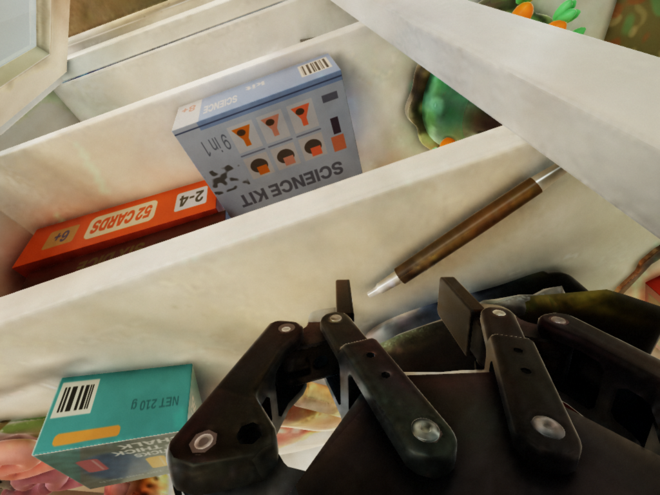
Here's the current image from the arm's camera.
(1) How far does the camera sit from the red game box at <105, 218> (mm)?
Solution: 426 mm
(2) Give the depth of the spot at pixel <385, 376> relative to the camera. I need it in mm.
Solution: 83 mm
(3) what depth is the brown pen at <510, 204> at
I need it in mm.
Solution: 169 mm
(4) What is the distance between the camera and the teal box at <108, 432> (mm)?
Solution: 194 mm
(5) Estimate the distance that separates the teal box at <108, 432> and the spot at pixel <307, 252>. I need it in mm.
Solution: 169 mm
